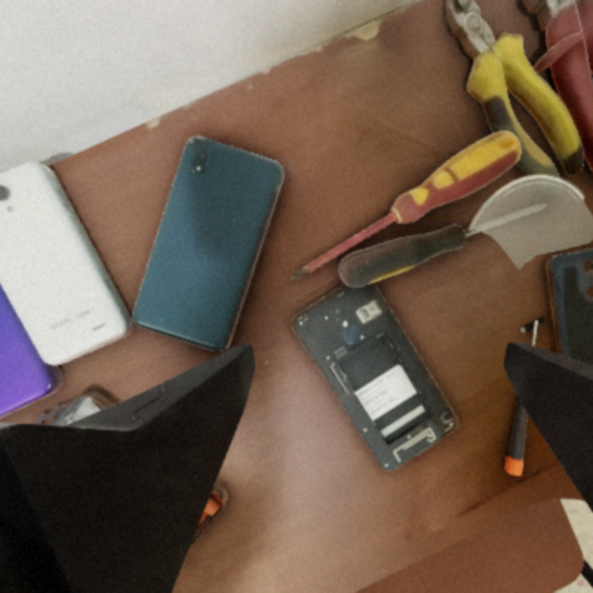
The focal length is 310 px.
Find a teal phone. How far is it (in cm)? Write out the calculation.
Position in the image: (221, 254)
Edge pixels: (177, 339), (238, 149)
Size in pixels = √((238 - 177)² + (339 - 149)²) = 200 px
Real size ≈ 14.2 cm
Distance = focal length × real size / size in pixels = 310 × 14.2 / 200 = 22.0 cm
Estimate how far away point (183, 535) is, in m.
0.07
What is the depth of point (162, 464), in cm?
6.1
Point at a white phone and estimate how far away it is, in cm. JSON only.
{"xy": [42, 276], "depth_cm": 21.4}
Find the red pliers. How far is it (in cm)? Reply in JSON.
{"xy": [570, 46], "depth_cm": 21.6}
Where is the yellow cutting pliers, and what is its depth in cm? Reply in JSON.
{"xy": [503, 60], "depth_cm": 22.5}
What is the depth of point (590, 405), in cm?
7.2
